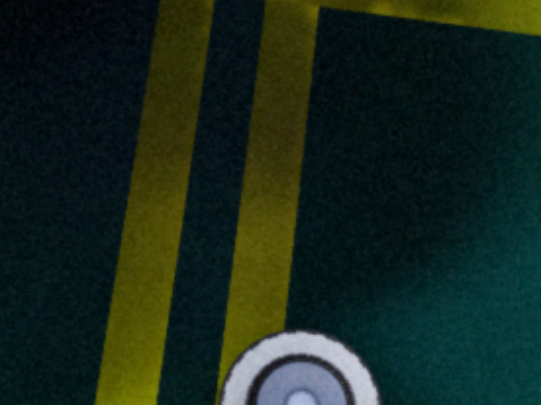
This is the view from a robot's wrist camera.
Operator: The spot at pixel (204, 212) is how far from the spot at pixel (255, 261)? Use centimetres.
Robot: 1.9
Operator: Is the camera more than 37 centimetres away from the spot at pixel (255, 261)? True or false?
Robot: False.
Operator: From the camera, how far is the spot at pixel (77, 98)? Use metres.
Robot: 0.231
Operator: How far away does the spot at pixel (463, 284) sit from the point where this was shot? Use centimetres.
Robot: 22.7
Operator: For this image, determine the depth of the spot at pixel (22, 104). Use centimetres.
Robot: 22.9
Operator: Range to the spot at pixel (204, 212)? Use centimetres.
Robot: 22.6
